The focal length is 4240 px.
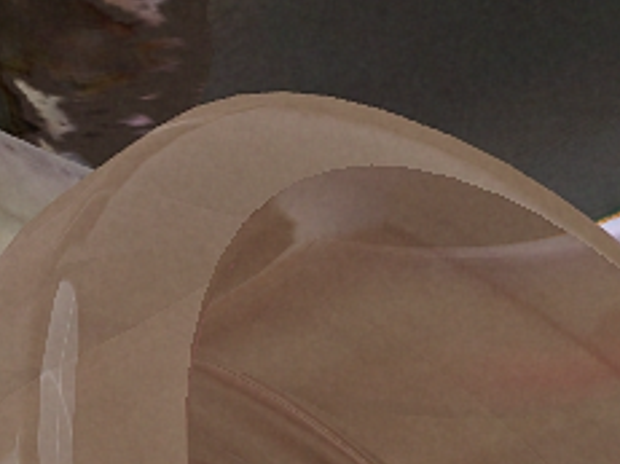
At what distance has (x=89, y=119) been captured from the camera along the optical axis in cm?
38.0

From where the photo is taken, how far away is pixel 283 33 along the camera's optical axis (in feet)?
1.269

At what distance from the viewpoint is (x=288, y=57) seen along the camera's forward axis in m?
0.383

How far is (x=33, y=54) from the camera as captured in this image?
38.6cm

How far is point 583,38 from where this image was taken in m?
0.367

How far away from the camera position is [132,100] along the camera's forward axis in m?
0.382

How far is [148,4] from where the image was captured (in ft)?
1.295

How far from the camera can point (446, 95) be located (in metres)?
0.368

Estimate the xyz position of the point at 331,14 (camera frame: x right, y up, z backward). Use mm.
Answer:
(2, 20, -387)

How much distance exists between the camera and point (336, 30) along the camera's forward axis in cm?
38.5
